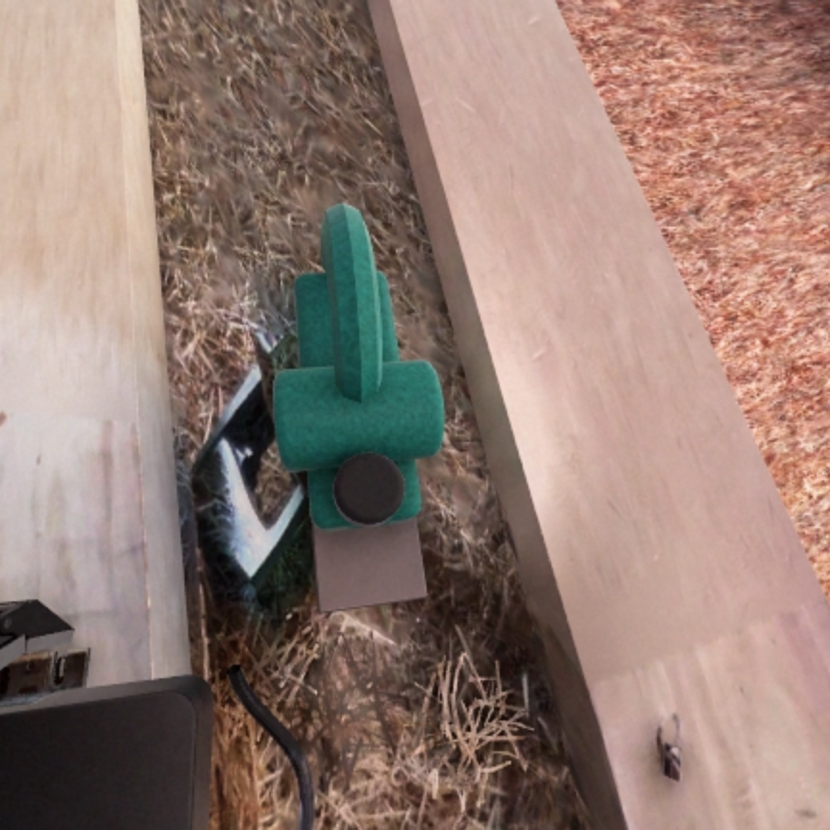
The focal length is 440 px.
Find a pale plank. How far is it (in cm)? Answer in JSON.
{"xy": [644, 558], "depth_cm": 28.9}
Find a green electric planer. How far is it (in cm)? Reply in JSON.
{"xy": [358, 498], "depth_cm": 25.8}
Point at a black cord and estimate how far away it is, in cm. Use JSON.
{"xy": [296, 759], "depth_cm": 27.5}
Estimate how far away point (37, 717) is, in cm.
8.2
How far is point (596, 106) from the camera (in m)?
0.43
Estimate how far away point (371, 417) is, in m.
0.27
